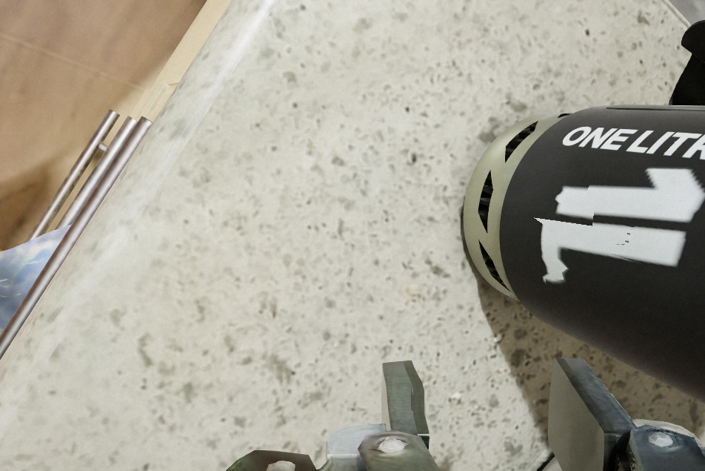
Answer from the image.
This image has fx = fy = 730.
In the end effector's frame, what displacement reaches the surface at (505, 35)?
A: left 4.6 cm; up 8.9 cm; forward 20.4 cm
B: left 4.6 cm; down 8.9 cm; forward 20.4 cm
C: right 4.6 cm; up 8.9 cm; forward 20.4 cm
D: right 4.6 cm; down 8.9 cm; forward 20.4 cm

C

How much left-right adjustment before the fingers are lined up with the surface at (69, 380)?
A: right 14.7 cm
B: left 14.7 cm

B

In order to align with the surface at (28, 329), should the arm translate left or right?
A: right
B: left

B

Determine the axial distance between the fingertips and the surface at (69, 380).
A: 13.0 cm
B: 9.1 cm
C: 6.3 cm

A

If the hand keeps moving straight where it points, how far until the fingertips are level with the surface at (28, 329)?
A: 8.1 cm
B: 13.6 cm

B

